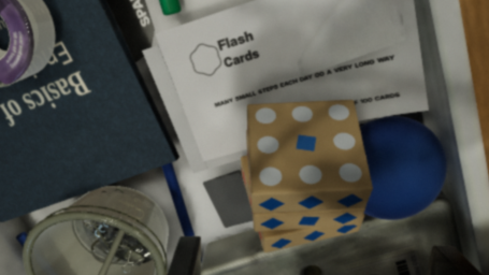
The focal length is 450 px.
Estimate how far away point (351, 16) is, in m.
0.222
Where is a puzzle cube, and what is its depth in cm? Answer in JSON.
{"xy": [325, 199], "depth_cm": 21.1}
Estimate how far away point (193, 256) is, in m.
0.140
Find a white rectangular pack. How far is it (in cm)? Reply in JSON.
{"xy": [210, 71], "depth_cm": 24.6}
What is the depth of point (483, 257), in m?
0.261
